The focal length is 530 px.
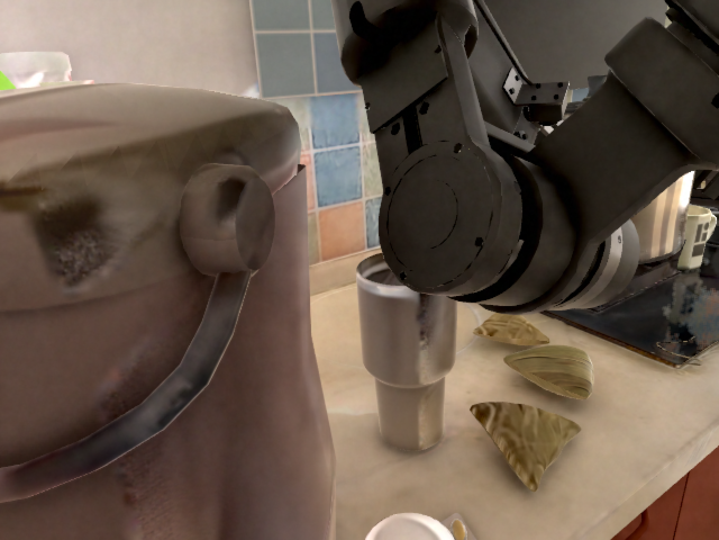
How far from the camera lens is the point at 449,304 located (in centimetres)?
48.3

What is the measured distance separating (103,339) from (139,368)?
1.8 cm

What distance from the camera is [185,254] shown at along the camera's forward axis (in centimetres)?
20.1

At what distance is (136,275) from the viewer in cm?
18.7

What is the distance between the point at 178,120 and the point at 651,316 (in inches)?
30.57

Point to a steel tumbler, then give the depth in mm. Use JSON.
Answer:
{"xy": [408, 403], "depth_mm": 518}

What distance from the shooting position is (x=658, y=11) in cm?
128.1

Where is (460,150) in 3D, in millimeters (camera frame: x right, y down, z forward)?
(41, -48, 212)

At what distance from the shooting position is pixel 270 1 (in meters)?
0.77

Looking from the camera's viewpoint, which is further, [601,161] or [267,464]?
[267,464]

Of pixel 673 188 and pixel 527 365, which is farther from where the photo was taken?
pixel 673 188

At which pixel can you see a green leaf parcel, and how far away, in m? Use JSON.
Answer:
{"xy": [534, 362], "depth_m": 0.623}

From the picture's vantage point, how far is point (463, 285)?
0.21 m

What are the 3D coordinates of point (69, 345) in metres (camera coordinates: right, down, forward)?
(-0.101, 0.026, 0.183)

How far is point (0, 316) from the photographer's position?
175mm

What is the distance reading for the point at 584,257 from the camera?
0.755 feet

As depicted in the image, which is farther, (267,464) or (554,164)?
(267,464)

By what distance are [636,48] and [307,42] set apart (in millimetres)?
700

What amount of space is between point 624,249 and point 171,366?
0.732 ft
